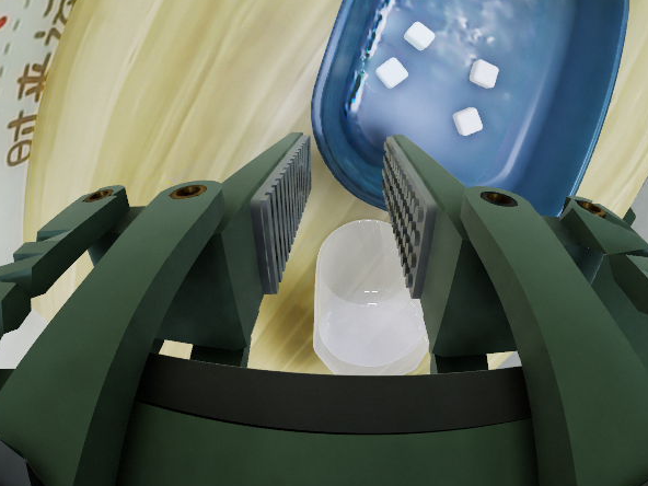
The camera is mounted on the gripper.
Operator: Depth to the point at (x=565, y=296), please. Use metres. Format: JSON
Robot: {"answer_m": 0.021}
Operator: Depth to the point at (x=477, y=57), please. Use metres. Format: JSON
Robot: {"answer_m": 0.172}
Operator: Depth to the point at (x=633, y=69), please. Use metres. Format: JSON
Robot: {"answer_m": 0.148}
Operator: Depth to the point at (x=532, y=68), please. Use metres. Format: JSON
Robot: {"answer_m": 0.168}
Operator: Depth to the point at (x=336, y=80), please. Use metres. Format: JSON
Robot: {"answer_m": 0.156}
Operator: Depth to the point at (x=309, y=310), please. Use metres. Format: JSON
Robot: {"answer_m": 0.272}
